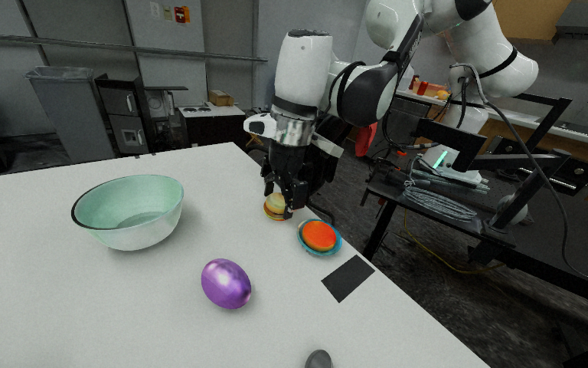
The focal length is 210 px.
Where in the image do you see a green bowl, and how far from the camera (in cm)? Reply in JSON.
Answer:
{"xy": [133, 221], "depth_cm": 43.3}

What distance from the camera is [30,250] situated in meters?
0.358

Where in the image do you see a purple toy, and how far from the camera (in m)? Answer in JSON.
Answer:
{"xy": [231, 288], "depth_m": 0.293}

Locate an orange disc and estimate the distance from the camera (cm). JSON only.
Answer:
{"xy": [326, 238], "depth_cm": 43.6}

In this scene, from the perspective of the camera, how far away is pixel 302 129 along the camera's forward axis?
37.2 cm

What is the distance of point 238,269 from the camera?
12.47 inches

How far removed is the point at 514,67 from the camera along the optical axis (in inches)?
23.17

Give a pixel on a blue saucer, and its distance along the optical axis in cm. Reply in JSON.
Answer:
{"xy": [302, 241], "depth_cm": 42.7}

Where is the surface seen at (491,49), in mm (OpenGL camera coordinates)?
(552, 375, -594)

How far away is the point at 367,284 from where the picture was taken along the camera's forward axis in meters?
0.387

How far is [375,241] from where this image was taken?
1.161 meters

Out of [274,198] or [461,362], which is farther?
[274,198]

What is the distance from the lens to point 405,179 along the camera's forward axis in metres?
0.784

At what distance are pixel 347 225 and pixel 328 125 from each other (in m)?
1.021

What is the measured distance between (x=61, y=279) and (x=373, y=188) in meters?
0.777

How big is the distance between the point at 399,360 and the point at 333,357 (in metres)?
0.093

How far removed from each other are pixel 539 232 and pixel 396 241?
97.4 centimetres

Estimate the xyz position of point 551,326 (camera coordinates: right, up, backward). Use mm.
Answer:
(1458, -803, -1205)

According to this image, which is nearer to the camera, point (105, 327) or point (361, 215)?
point (105, 327)

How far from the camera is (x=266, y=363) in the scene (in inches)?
10.75
